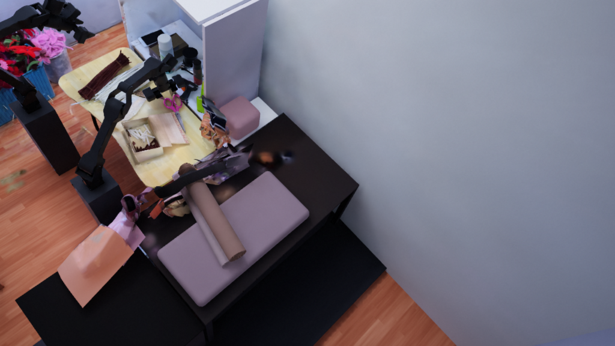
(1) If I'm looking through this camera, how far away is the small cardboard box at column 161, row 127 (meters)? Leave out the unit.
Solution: 1.97
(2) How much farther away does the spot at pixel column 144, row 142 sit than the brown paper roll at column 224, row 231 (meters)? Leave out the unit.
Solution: 0.33
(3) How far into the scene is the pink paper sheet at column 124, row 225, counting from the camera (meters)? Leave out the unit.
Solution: 1.72
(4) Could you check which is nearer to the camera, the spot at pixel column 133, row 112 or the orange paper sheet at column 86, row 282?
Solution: orange paper sheet at column 86, row 282
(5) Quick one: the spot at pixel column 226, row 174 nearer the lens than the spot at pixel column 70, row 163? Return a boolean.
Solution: True
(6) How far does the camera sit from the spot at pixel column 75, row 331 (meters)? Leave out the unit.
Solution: 1.59
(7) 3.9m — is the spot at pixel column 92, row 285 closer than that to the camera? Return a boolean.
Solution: True
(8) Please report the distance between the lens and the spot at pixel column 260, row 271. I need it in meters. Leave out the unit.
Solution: 1.75
